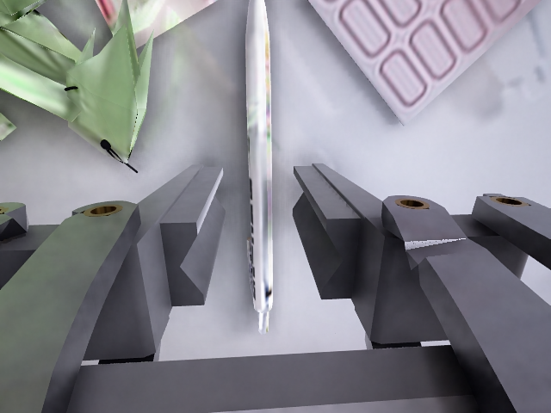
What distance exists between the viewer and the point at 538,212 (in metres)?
0.050

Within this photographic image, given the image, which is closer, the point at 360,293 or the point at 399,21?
the point at 360,293

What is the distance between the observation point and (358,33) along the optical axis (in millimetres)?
107

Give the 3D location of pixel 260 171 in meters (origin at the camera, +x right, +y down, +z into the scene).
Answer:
(-0.006, -0.014, 0.114)

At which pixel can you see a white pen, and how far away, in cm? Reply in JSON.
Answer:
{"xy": [256, 54], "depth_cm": 10.1}

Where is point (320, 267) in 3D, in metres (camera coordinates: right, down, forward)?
(0.012, 0.016, 0.074)

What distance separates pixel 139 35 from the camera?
0.336 feet

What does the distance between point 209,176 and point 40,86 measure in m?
0.065

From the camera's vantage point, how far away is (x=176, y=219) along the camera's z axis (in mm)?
62

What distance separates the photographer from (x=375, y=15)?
10.5cm

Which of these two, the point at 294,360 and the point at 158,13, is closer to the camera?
the point at 294,360

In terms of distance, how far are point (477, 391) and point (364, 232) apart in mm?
40

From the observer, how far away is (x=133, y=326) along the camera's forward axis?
53 mm

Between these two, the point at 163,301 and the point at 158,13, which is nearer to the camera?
the point at 163,301

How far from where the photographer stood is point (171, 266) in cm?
6.3

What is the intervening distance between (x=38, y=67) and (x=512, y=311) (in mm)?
133

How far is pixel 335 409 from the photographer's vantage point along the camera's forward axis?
2.2 centimetres

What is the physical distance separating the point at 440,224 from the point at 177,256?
51mm
